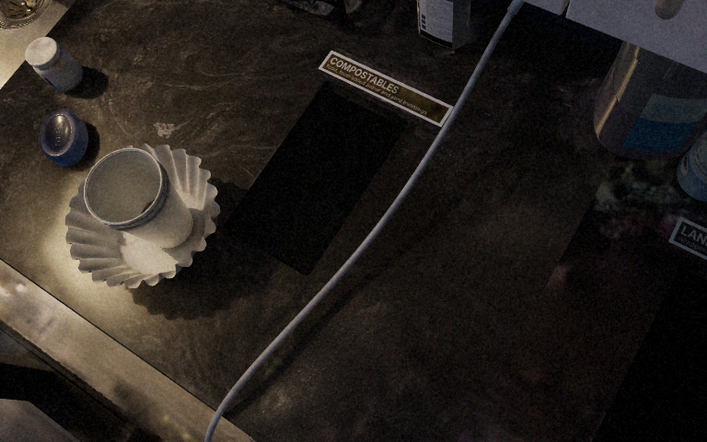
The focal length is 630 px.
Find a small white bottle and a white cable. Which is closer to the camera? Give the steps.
Small white bottle: pixel (62, 78), depth ~ 84.6 cm
White cable: pixel (360, 250), depth ~ 70.6 cm
Depths: 70.6 < 84.6
Closer to the camera: white cable
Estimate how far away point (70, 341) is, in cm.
163.2
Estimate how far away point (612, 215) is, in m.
0.716
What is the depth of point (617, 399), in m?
1.196
